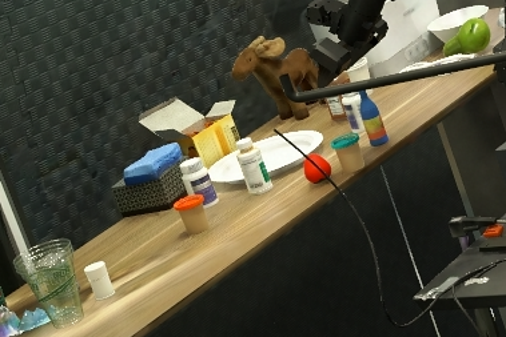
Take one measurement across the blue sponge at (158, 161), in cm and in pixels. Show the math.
Real span: about 12.1 cm
Edges: (125, 185), (179, 146)
Apparent span = sqrt((179 - 125)^2 + (185 - 146)^2) = 67 px
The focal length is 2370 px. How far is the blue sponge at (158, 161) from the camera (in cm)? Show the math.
Depth = focal length * real span / apparent span = 2370 * 12.1 / 67 = 428.0 cm
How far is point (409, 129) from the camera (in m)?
4.146
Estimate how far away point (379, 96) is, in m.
4.425
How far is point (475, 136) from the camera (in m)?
4.846
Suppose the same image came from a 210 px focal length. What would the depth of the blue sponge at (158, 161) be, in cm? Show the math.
Depth = focal length * real span / apparent span = 210 * 12.1 / 67 = 37.9 cm
